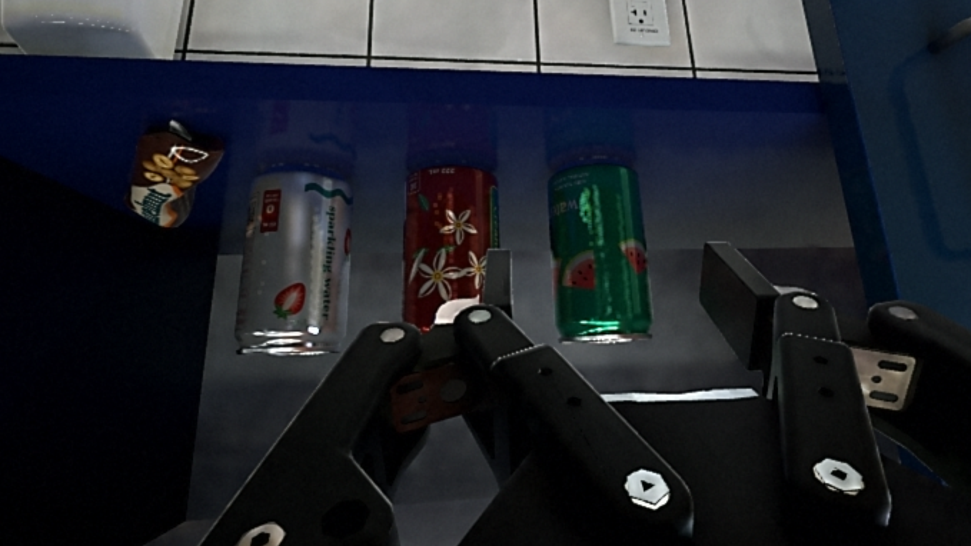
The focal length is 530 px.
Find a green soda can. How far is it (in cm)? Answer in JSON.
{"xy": [582, 223], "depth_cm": 29.6}
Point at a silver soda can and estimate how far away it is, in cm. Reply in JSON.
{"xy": [301, 249], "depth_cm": 28.5}
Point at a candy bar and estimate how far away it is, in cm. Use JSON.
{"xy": [160, 196], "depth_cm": 27.8}
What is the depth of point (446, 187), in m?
0.296
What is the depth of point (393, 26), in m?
0.639
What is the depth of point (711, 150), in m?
0.308
